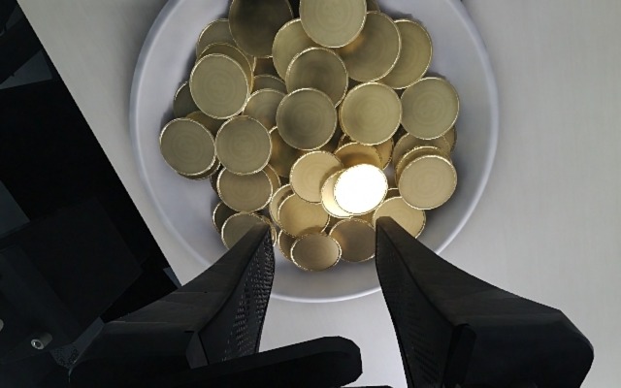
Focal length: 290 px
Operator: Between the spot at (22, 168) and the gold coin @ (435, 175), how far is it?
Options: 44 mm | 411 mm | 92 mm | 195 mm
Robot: 411 mm
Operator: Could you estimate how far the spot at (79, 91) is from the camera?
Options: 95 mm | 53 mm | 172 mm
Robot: 172 mm
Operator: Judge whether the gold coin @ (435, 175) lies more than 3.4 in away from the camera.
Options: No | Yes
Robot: Yes
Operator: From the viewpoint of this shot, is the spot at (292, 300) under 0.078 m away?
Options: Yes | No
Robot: No
